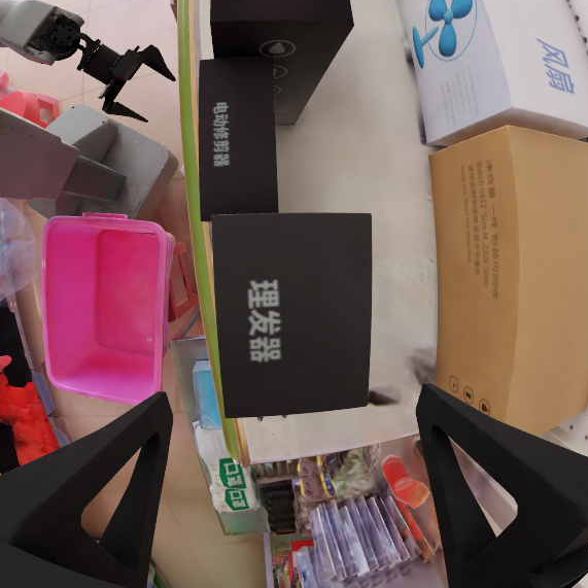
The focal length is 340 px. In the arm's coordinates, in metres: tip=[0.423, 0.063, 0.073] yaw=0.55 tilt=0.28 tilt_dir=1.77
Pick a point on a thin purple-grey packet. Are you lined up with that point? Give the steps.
Thin purple-grey packet: pixel (385, 533)
Spot straight below the gripper: (287, 381)
Offset right in the picture ≈ 0.142 m
Offset up in the picture ≈ -0.319 m
Picture right, in the arm's axes = (cos(yaw), sin(yaw)) = (cos(0.55), sin(0.55)) = (0.853, 0.523)
Picture up, in the arm's axes = (-sin(yaw), cos(yaw)) = (-0.523, 0.853)
Move = offset right × picture right + offset up × picture up = 0.142 × (0.853, 0.523) + (-0.319) × (-0.523, 0.853) = (0.288, -0.198) m
New position = tip + move = (0.423, 0.063) + (0.288, -0.198) = (0.711, -0.135) m
Distance to move = √(0.288² + (-0.198)²) = 0.349 m
Lined up (within 0.02 m)? 0.349 ≥ 0.02, so no
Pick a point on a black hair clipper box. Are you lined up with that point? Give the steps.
Black hair clipper box: pixel (277, 263)
Spot straight below the gripper: (287, 381)
Offset right in the picture ≈ -0.003 m
Offset up in the picture ≈ 0.047 m
Picture right, in the arm's axes = (cos(yaw), sin(yaw)) = (cos(0.55), sin(0.55)) = (0.853, 0.523)
Picture up, in the arm's axes = (-sin(yaw), cos(yaw)) = (-0.523, 0.853)
Move = offset right × picture right + offset up × picture up = -0.003 × (0.853, 0.523) + 0.047 × (-0.523, 0.853) = (-0.027, 0.039) m
New position = tip + move = (0.423, 0.063) + (-0.027, 0.039) = (0.396, 0.102) m
Distance to move = √((-0.027)² + 0.039²) = 0.047 m
Lined up (within 0.02 m)? 0.047 ≥ 0.02, so no
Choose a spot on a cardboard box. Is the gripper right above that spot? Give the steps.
Cardboard box: pixel (521, 352)
Spot straight below the gripper: (287, 381)
Offset right in the picture ≈ 0.182 m
Offset up in the picture ≈ -0.025 m (as if seen from straight overhead; perspective puts the point's pixel above the landing spot)
Picture right, in the arm's axes = (cos(yaw), sin(yaw)) = (cos(0.55), sin(0.55)) = (0.853, 0.523)
Picture up, in the arm's axes = (-sin(yaw), cos(yaw)) = (-0.523, 0.853)
Move = offset right × picture right + offset up × picture up = 0.182 × (0.853, 0.523) + (-0.025) × (-0.523, 0.853) = (0.168, 0.074) m
New position = tip + move = (0.423, 0.063) + (0.168, 0.074) = (0.591, 0.137) m
Distance to move = √(0.168² + 0.074²) = 0.184 m
Lined up (within 0.02 m)? 0.184 ≥ 0.02, so no
